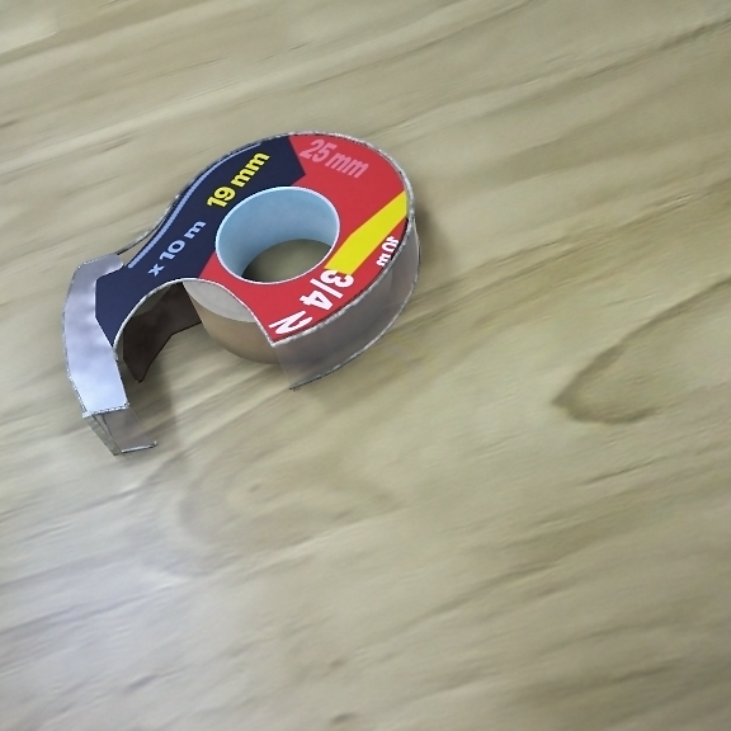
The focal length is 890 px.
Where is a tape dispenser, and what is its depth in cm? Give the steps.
Pixel: (192, 236)
Edge pixels: (63, 352), (414, 207)
Size in the image = √((414 - 63)² + (352 - 207)²) = 380 px
Real size ≈ 8.5 cm
Distance = focal length × real size / size in the image = 890 × 8.5 / 380 = 19.9 cm
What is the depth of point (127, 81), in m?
0.278
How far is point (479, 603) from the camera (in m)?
0.170
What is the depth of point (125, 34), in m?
0.292
